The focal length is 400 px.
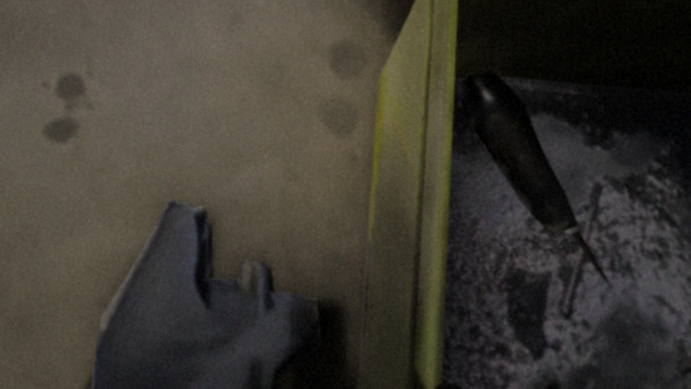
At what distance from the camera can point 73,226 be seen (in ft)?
0.866

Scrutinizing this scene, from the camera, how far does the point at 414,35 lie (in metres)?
0.215

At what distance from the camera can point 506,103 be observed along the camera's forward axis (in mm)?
299

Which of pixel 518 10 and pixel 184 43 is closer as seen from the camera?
pixel 518 10

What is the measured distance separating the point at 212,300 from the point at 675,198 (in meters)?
0.346

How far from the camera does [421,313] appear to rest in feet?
0.477

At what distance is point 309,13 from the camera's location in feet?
1.025

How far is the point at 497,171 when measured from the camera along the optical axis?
0.313 m

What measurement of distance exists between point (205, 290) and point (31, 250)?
14.1 cm

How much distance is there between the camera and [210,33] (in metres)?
0.296

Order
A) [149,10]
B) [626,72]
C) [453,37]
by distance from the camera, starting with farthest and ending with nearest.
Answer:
[626,72] → [149,10] → [453,37]

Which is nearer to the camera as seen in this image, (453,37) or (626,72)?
(453,37)

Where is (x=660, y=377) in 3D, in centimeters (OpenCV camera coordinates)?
(21.2, 12.5, 32.1)

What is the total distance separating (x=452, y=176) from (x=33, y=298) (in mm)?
314

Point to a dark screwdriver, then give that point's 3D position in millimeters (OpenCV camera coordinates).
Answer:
(514,158), at (115, -28, 304)

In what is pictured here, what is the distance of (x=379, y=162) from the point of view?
28.3cm

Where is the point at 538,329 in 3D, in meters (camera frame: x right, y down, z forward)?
(0.128, 0.092, 0.306)

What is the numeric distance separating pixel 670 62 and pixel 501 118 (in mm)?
114
